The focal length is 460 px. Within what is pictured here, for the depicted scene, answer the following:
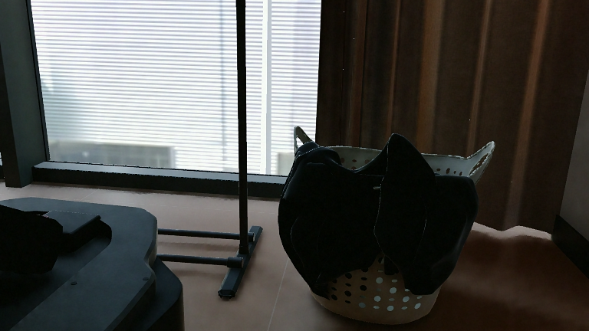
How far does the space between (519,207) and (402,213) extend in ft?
2.653

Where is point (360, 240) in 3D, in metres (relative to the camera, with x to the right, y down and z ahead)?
(0.124, 0.141, 0.852)

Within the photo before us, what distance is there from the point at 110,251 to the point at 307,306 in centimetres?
50.7

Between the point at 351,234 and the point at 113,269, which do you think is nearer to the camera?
the point at 113,269

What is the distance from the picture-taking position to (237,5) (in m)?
1.030

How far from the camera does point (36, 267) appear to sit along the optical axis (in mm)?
586

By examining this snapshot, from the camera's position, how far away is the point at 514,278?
114.9cm

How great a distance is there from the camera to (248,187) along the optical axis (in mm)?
1651

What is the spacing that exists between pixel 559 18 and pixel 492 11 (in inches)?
6.87

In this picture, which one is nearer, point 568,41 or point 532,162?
point 568,41

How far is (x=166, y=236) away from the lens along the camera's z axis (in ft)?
4.365

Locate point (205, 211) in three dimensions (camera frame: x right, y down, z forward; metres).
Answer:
(-0.296, 0.152, 1.527)

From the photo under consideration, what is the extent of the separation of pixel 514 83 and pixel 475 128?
6.88 inches

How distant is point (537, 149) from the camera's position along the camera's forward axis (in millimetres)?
1362

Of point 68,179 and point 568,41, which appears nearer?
point 568,41

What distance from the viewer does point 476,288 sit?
1.098m

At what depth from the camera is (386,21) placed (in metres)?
1.236

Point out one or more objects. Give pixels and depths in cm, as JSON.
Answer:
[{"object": "black shirt", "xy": [345, 252], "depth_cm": 85.6}, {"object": "black garment", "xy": [437, 206], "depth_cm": 77.3}, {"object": "clothes rack", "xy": [254, 234], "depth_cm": 127.0}]
